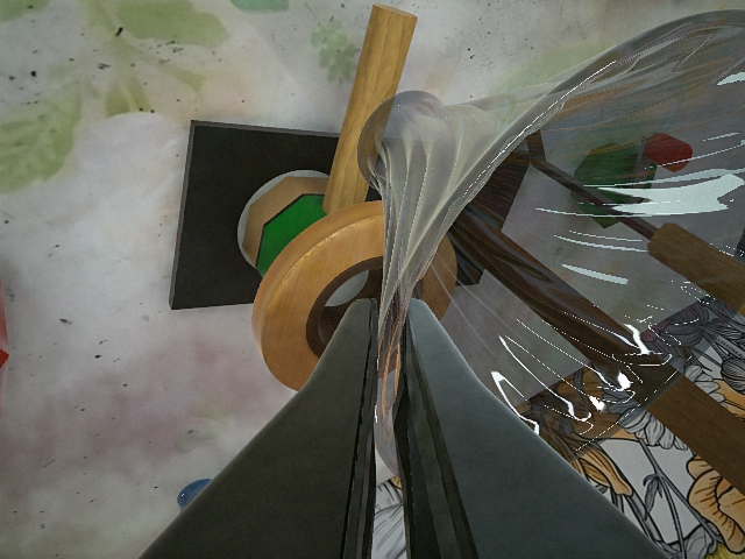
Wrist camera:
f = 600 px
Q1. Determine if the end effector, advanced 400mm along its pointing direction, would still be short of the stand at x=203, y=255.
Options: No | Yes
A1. No

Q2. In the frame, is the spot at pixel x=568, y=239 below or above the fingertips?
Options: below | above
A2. above

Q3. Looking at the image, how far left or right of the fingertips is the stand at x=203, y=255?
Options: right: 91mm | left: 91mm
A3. left: 91mm

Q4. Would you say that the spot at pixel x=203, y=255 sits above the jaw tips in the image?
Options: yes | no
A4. yes

